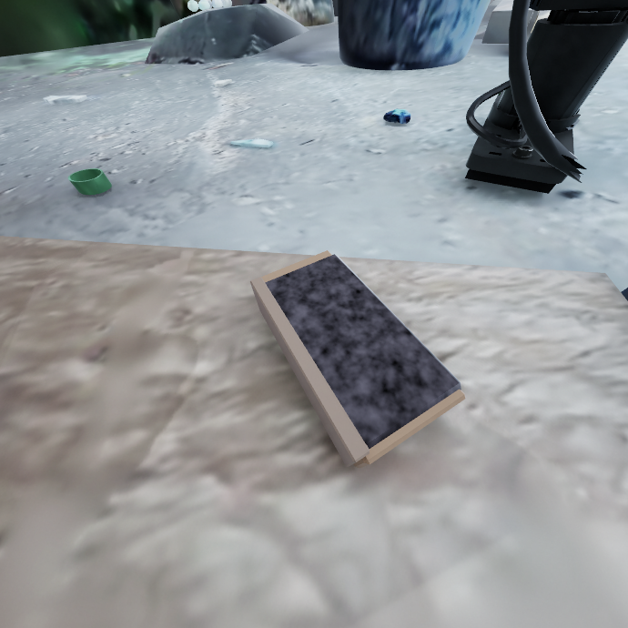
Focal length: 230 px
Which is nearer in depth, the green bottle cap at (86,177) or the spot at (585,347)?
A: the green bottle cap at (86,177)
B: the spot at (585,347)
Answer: B
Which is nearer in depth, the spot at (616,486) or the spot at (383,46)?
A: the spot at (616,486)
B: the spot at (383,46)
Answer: A
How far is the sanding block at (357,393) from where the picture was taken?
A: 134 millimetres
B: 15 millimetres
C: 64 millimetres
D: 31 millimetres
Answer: C
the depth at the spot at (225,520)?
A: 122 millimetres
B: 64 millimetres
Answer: B
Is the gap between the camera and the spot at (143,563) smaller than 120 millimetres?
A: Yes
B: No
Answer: A
